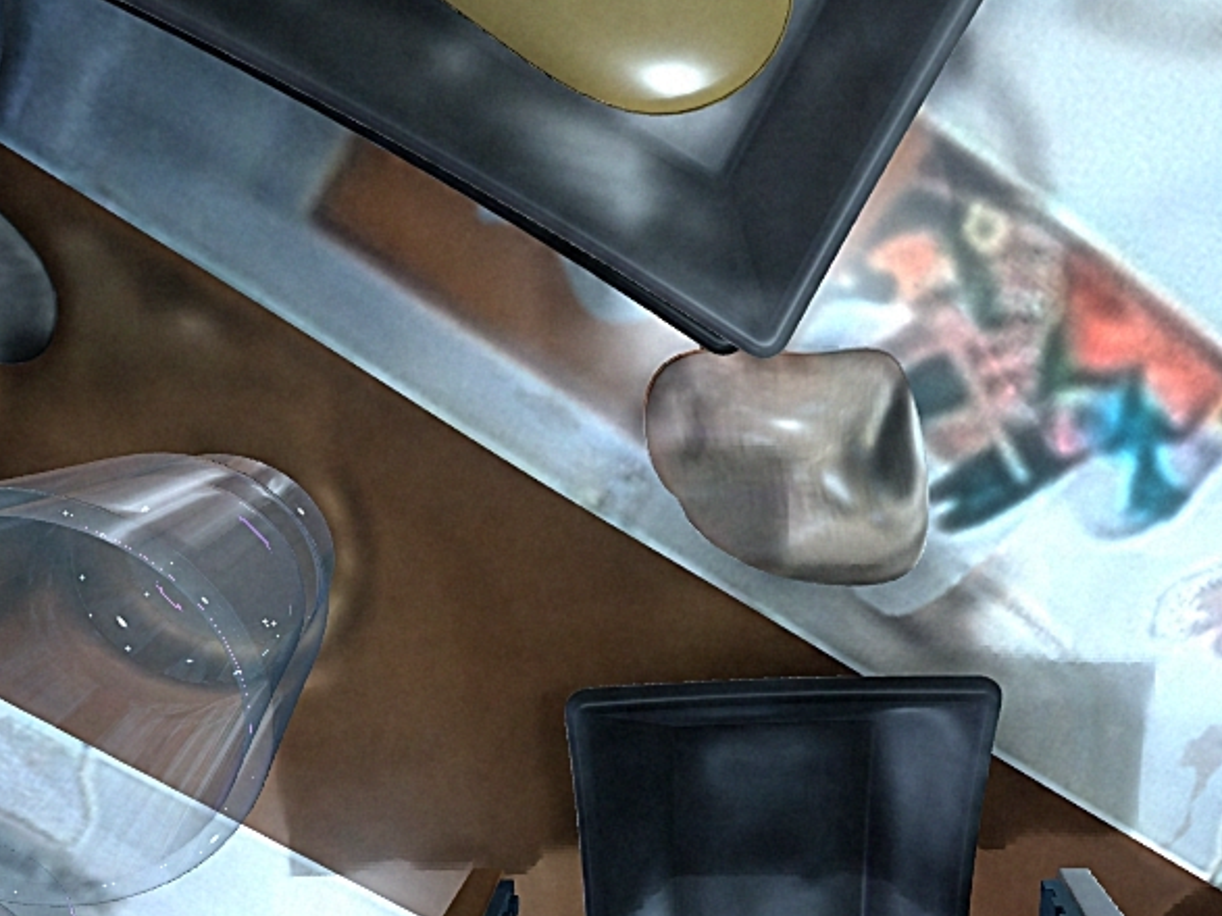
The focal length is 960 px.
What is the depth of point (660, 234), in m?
0.119
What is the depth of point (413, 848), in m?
0.179
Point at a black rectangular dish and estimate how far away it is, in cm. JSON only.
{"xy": [723, 833], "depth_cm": 17.2}
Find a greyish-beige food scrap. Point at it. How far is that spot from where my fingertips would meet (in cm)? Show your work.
Where the fingertips would meet: pixel (777, 899), depth ≈ 16.0 cm
Greyish-beige food scrap: pixel (819, 509), depth ≈ 15.6 cm
Ahead = object depth − fingertip depth = 15.6 − 16.0 = -0.4 cm
Right of the fingertips ≈ 0.7 cm
Down from the fingertips ≈ -6.6 cm
Total distance = √(ahead² + right² + down²) = √((-0.4)² + 0.7² + (-6.6)²) = 6.6 cm
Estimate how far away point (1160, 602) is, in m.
0.176
